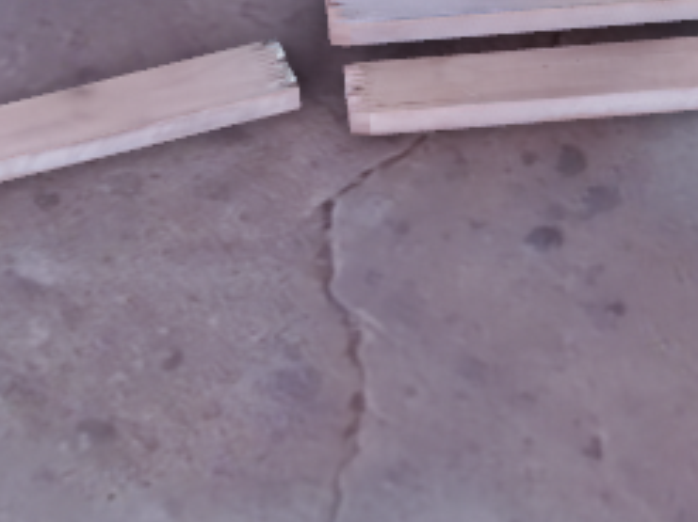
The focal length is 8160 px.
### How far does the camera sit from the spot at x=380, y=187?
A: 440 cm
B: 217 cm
A: 440 cm

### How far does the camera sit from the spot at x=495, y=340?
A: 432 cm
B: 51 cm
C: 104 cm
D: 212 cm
A: 432 cm

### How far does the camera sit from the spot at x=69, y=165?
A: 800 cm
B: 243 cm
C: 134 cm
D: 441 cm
D: 441 cm

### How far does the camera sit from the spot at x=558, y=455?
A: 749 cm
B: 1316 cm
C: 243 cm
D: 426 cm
D: 426 cm

